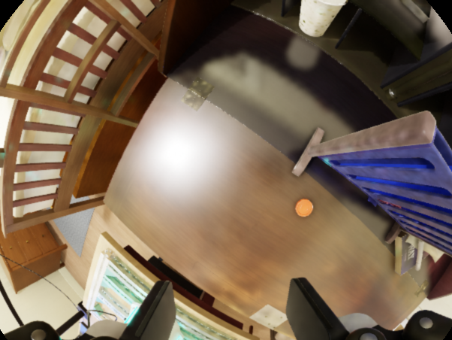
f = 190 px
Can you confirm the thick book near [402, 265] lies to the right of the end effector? Yes.
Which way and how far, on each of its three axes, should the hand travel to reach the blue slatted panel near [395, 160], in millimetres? Go 142 mm to the right, 67 mm up and 43 mm forward.
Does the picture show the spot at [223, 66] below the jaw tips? No.
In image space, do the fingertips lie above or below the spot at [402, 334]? The fingertips appear above the spot at [402, 334] in the picture.
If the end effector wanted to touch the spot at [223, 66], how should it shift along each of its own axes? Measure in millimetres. In gripper coordinates, the offset from the fingertips to the spot at [223, 66] is 7 mm to the left, 257 mm up and 233 mm forward.
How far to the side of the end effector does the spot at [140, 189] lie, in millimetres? From here, 183 mm to the left.
